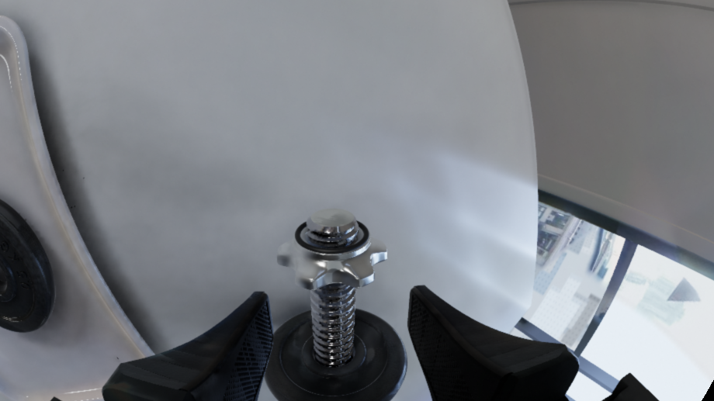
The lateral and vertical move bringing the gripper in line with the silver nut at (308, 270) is 1.3 cm to the left and 1.3 cm up.
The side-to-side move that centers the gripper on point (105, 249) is 13.3 cm to the left.
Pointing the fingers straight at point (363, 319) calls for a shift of 1.9 cm to the right and 5.8 cm down.
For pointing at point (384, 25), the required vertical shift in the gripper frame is up.
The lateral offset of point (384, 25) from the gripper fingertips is 3.1 cm to the right.
